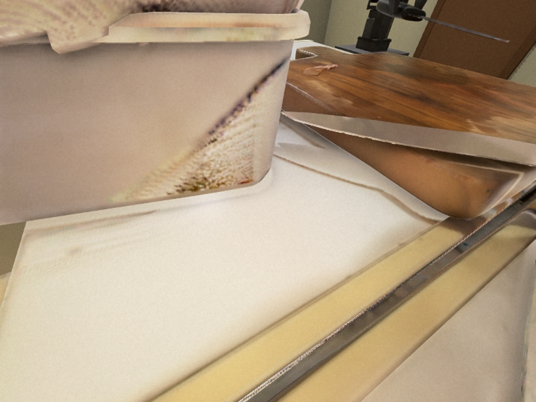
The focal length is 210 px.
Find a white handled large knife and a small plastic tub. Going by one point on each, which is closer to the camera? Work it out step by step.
White handled large knife: at (522, 149), depth ~ 14.2 cm
Small plastic tub: at (123, 148), depth ~ 10.7 cm
Compare the depths: 10.7 < 14.2
Closer to the camera: small plastic tub
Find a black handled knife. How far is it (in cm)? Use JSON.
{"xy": [407, 14], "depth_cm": 30.0}
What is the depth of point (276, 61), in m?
0.101
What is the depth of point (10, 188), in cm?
10.7
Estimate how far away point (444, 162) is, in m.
0.140
